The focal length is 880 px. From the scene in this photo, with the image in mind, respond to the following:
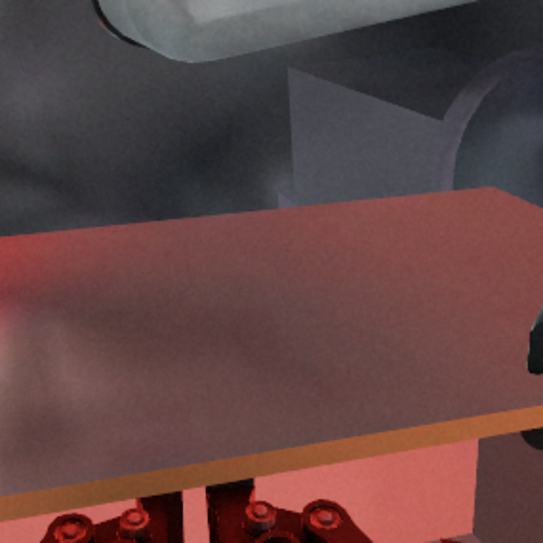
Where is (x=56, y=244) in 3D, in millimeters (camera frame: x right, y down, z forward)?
(-41, -5, 165)

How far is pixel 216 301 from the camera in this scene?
0.140 metres

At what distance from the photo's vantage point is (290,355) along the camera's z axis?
124 mm

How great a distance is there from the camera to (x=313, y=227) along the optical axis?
176 millimetres

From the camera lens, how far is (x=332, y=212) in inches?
7.28

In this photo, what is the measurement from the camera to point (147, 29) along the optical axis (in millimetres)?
646

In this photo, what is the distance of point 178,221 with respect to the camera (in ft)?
0.585

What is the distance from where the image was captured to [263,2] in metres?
0.653

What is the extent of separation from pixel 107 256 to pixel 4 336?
3.5cm

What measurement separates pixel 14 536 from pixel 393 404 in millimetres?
111

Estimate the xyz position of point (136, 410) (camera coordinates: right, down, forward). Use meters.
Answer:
(-0.017, 0.017, 0.109)

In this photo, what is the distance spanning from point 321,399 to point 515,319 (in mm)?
39

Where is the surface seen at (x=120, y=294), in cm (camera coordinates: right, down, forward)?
(-2.4, 0.4, 14.3)

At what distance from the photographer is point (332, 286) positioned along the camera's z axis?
0.483 feet

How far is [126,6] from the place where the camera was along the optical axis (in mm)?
648
